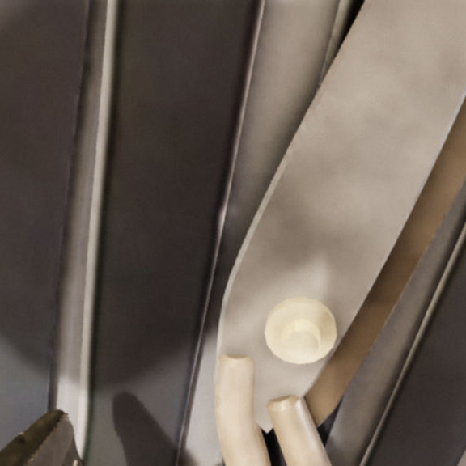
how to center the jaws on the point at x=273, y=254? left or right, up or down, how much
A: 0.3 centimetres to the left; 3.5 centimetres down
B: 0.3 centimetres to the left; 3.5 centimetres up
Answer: B
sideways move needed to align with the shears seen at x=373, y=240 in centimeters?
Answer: 1.7 centimetres to the right
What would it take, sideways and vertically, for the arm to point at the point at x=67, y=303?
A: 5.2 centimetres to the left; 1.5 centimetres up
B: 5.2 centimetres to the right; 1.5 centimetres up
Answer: A
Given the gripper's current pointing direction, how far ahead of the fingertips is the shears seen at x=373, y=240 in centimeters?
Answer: 1.5 centimetres
